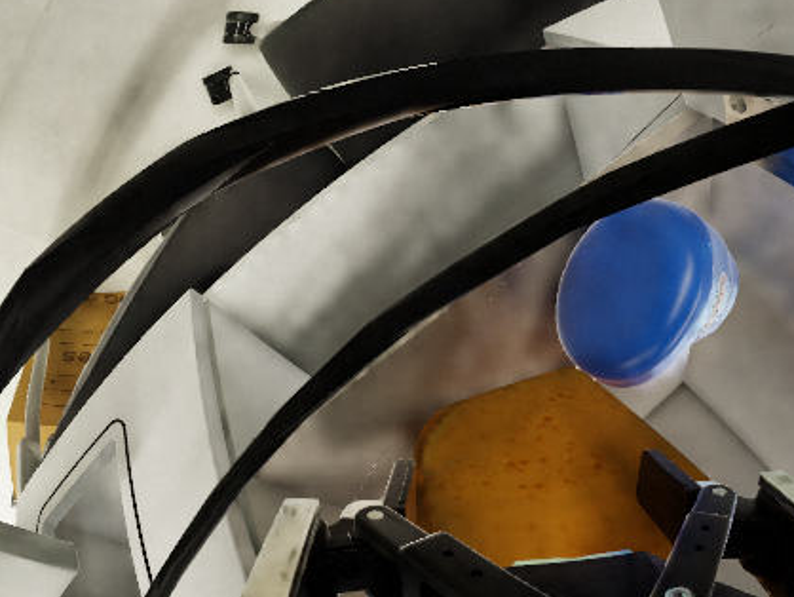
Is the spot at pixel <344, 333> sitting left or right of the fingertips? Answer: left
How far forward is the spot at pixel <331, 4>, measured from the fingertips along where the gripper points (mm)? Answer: 55
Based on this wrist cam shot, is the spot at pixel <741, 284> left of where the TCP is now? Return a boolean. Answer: false
